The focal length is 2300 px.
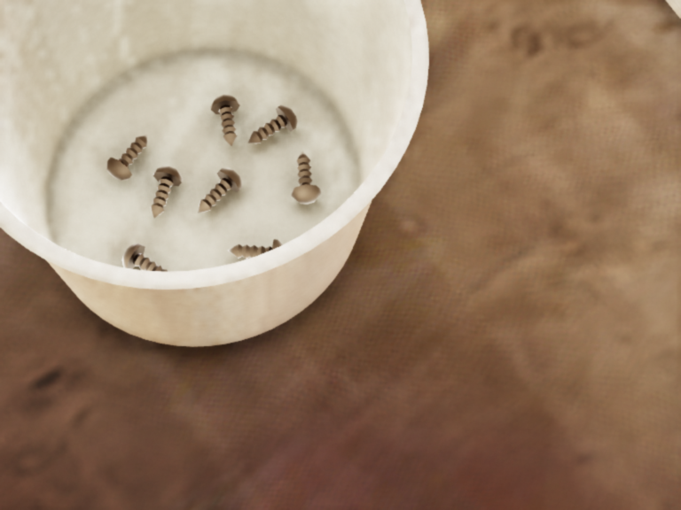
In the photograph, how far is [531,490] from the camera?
0.58 meters

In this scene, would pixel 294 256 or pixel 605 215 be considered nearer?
pixel 294 256

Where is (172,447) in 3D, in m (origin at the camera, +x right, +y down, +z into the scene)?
(-0.043, 0.049, 0.588)

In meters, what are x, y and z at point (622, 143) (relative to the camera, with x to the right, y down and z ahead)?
(0.076, -0.030, 0.622)

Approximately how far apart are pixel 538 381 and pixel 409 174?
6.8 centimetres

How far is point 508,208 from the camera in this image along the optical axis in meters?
0.61

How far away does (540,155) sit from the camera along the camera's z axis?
621mm

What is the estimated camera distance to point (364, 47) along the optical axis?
58.7 cm

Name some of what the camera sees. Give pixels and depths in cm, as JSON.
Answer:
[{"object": "loose screw", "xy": [220, 105], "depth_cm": 61.7}]

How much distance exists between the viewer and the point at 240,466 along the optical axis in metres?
0.59

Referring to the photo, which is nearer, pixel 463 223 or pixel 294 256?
pixel 294 256

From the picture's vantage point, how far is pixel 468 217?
614 millimetres

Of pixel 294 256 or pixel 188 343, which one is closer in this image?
pixel 294 256

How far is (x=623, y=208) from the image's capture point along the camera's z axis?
0.61m

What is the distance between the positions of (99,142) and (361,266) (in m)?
0.08

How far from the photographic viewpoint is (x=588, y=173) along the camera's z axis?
61.8 centimetres

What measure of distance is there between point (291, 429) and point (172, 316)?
0.160 ft

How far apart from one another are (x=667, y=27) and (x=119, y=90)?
0.500ft
